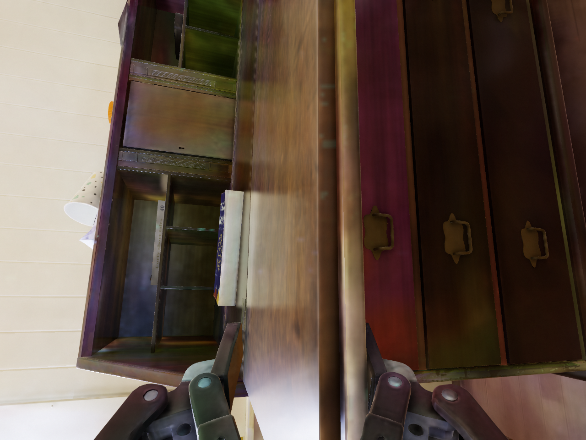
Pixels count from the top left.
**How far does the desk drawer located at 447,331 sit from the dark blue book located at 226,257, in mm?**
Around 380 mm

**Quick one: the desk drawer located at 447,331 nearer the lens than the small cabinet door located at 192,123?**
Yes

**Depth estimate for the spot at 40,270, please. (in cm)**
Around 84.1 cm

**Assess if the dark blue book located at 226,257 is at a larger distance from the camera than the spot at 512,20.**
No

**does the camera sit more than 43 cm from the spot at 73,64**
Yes

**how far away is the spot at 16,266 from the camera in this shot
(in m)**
Around 0.828 m

